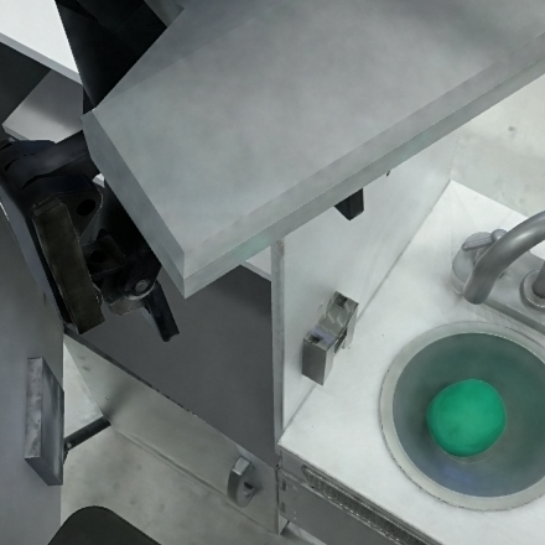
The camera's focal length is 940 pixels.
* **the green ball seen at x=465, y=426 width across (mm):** 67
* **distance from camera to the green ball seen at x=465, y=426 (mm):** 782
